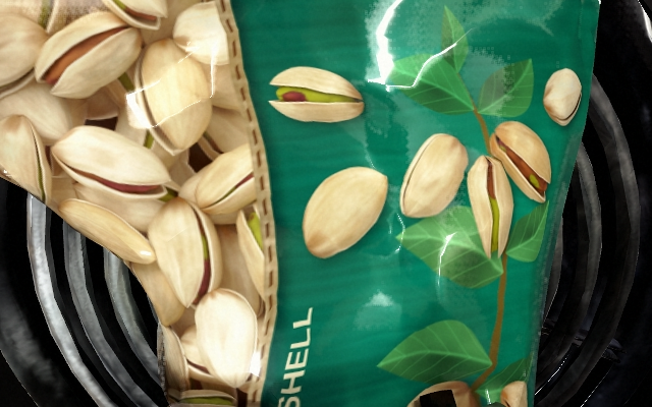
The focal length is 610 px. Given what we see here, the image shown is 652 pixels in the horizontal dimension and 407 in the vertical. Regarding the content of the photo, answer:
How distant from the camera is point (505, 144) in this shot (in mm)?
129

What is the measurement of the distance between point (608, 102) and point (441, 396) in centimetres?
10.1

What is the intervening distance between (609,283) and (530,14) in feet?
0.316

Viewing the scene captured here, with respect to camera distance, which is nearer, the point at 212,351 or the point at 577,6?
the point at 212,351

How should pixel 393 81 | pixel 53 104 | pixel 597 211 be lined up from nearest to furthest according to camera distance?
pixel 53 104
pixel 393 81
pixel 597 211

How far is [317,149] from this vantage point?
0.379ft

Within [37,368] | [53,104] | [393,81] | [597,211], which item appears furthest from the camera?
[37,368]

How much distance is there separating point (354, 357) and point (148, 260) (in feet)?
0.140

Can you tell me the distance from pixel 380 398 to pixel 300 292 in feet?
0.086

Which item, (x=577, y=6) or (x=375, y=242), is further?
(x=577, y=6)

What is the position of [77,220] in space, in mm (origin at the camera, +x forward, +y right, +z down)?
(115, -47, 3)

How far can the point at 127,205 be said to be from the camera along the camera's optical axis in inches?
4.43

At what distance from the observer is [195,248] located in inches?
4.50

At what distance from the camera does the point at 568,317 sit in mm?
193

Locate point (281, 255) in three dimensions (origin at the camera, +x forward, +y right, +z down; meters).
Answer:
(0.113, -0.008, 0.010)

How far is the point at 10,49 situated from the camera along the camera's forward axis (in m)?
0.102

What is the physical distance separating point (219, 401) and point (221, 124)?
0.052 metres

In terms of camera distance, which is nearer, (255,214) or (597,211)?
(255,214)

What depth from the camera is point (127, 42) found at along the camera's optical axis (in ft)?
0.363

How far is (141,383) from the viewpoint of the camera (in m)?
0.202

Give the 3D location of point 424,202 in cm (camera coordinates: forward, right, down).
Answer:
(11.9, 1.9, 0.0)

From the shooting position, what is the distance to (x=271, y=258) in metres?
0.112

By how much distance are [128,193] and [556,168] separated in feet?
0.304
